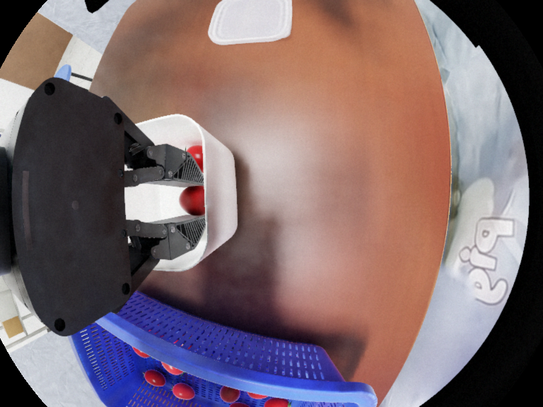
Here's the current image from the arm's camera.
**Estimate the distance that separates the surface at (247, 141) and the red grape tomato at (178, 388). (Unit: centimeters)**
37.4

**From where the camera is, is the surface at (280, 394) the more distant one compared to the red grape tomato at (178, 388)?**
Nope

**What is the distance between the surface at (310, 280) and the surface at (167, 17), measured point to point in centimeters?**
46.5

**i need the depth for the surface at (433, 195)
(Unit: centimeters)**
20.0

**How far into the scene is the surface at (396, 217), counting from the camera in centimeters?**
20.6

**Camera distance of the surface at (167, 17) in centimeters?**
22.7

